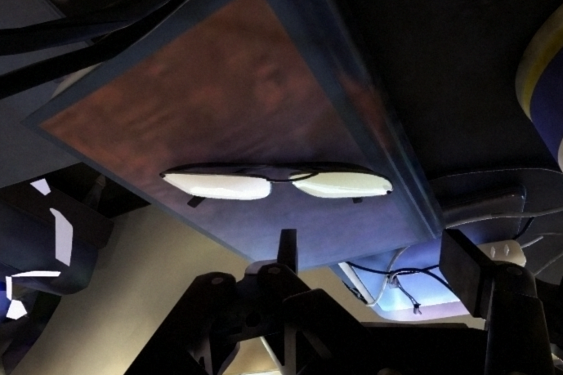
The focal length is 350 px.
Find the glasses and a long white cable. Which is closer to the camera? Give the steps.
Glasses: pixel (215, 183), depth ≈ 19.1 cm
Long white cable: pixel (553, 209), depth ≈ 28.1 cm
Compare the depths: 19.1 < 28.1
Closer to the camera: glasses
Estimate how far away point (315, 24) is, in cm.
13.8
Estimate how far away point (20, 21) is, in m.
0.48
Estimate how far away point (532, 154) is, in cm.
27.7
